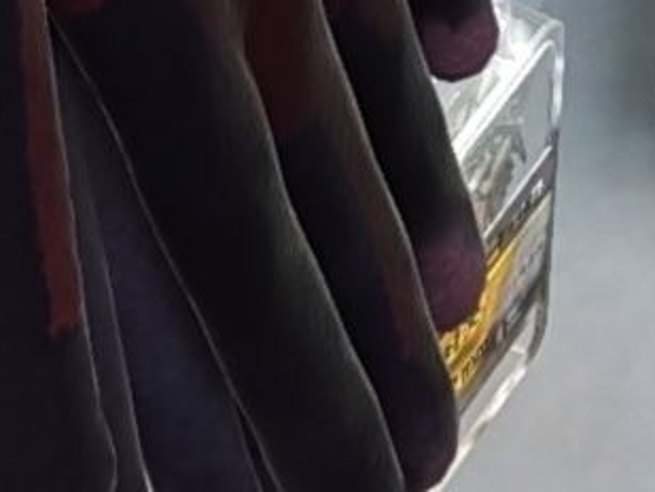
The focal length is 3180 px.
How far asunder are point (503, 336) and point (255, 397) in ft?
0.95

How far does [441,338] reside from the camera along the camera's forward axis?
0.61 meters

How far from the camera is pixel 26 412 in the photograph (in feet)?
1.03

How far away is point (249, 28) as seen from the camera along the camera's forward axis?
0.34 metres

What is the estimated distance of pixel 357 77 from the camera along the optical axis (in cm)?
37.5

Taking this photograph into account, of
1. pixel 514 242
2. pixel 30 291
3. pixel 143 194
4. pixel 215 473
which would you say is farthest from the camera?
pixel 514 242

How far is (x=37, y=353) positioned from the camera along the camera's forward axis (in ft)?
1.02

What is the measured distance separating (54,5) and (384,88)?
0.07 metres

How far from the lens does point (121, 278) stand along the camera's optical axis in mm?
345

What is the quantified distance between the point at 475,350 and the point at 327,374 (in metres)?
0.27

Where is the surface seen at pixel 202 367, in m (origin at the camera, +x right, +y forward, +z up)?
(-0.014, 0.360, -0.014)

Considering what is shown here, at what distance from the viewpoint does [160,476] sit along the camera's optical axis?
36.7cm

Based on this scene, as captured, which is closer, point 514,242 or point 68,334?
point 68,334

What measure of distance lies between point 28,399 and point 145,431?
0.05m

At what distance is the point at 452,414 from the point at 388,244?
0.113 ft

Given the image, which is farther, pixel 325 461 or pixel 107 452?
pixel 325 461

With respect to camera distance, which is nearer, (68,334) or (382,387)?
(68,334)

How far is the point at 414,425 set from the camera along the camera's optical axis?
0.40 metres

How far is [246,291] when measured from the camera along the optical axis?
346 mm

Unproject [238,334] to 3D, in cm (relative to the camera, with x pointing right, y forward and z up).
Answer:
(-1.0, 35.0, -1.0)

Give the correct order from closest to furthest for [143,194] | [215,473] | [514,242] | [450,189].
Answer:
[143,194], [215,473], [450,189], [514,242]

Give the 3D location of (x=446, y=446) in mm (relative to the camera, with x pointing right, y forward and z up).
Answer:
(15, 402, -25)

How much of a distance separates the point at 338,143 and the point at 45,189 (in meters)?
0.06
